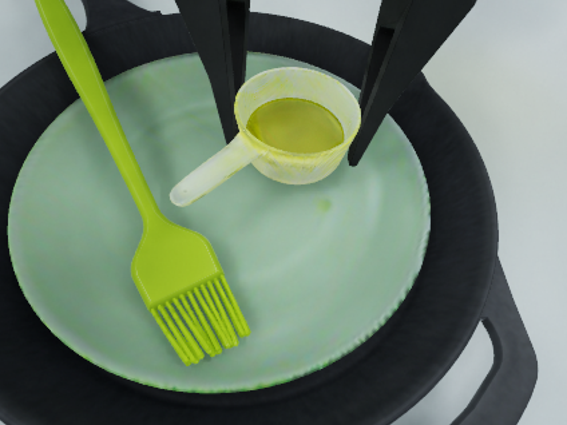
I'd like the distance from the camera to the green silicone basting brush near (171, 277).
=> approximately 12.1 cm
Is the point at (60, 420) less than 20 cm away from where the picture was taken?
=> yes
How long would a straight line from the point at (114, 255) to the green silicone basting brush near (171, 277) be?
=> approximately 3.4 cm
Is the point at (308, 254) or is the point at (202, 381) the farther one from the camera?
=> the point at (308, 254)
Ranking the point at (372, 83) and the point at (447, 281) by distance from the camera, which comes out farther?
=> the point at (372, 83)
